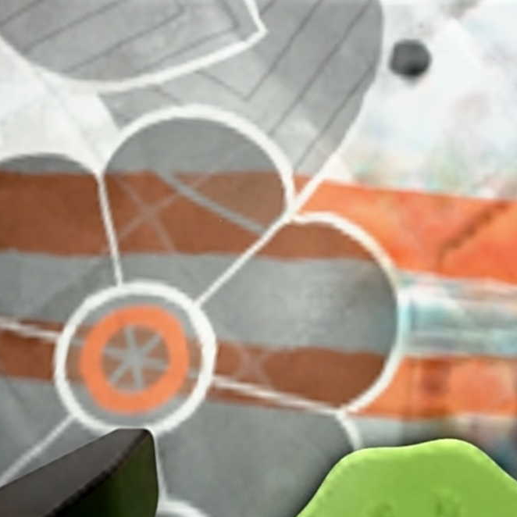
The forward distance from the fingertips along the tool axis to point x=348, y=274 is 45 mm.
The lateral and vertical move bringing the gripper in line with point x=348, y=274 is 8 mm left and 12 mm up.
